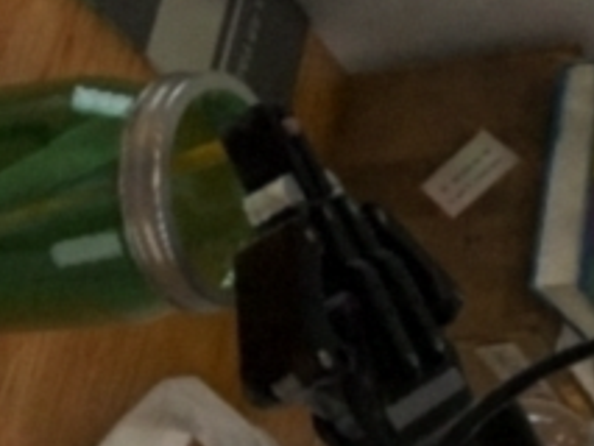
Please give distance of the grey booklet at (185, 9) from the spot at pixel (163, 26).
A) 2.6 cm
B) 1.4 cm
A)
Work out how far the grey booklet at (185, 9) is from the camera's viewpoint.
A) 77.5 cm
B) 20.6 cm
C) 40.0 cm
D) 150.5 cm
A)
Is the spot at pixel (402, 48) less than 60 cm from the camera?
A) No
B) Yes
A)
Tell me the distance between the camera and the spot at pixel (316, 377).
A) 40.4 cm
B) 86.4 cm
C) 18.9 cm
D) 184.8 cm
A)
